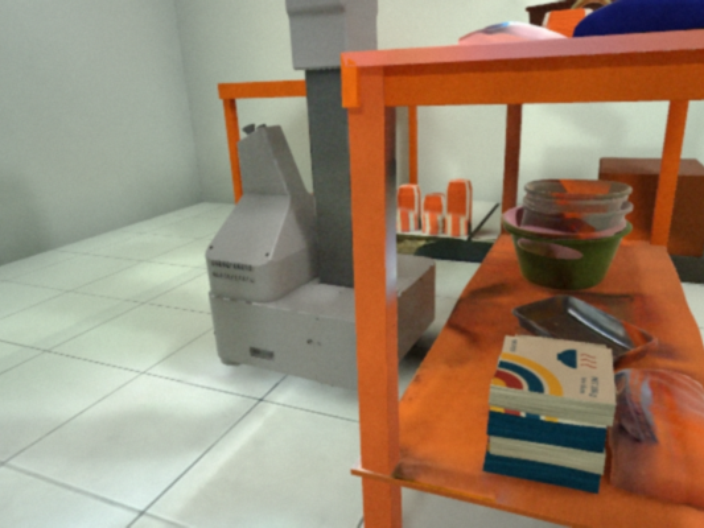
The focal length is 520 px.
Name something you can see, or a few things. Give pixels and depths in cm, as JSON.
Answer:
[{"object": "green plastic tub", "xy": [565, 275], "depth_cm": 150.3}, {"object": "transparent plastic bag", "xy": [663, 453], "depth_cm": 78.4}]

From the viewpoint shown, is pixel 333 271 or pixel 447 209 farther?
pixel 447 209

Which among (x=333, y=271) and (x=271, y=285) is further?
(x=333, y=271)

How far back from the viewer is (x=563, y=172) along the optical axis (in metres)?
2.738

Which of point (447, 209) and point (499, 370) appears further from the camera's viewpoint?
point (447, 209)

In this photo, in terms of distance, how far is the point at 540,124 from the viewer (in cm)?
271.2

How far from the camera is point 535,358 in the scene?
857mm

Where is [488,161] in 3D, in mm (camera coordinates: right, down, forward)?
(758, -570, 2887)

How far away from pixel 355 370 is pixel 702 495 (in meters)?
0.712

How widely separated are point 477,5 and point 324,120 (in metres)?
1.832

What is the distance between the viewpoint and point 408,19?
2829mm

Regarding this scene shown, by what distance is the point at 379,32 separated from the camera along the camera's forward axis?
2917 millimetres

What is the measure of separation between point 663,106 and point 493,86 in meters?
2.342

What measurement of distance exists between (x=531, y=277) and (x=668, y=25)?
1104mm

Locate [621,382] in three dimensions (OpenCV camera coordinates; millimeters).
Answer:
(526, 231, 1001)

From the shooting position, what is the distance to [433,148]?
9.818ft

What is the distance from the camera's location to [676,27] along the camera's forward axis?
53.9cm

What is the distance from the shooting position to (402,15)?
283.7cm
